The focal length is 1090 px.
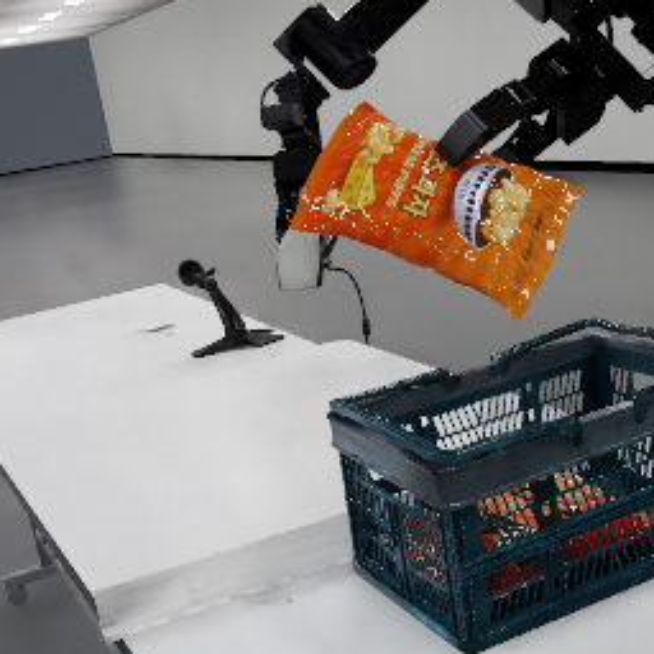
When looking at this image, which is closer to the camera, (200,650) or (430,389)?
(200,650)

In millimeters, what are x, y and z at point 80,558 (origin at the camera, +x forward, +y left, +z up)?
(1113, 252, -237)

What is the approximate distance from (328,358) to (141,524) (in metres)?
0.612

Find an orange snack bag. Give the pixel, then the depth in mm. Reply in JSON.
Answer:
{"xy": [509, 246], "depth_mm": 911}

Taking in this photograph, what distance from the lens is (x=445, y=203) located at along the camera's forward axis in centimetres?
92.0

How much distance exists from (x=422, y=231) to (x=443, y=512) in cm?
24.6

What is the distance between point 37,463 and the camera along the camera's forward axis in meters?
1.443

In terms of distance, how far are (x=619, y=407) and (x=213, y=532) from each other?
0.475 m

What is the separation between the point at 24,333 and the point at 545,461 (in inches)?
76.87

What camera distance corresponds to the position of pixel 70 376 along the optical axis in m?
2.071

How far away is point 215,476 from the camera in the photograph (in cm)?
128.5

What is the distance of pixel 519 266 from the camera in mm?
909

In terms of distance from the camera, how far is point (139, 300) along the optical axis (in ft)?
8.993

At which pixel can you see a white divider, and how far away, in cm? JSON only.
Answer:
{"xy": [174, 583], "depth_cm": 94.7}

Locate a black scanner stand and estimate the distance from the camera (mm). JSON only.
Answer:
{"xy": [233, 338], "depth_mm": 2075}

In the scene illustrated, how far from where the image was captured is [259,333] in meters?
2.088

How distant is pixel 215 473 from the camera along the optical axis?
1.293m

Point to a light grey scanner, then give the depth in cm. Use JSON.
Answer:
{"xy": [305, 261], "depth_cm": 161.4}

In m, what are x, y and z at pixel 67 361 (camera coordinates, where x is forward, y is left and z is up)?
(2.200, 0.516, -0.071)
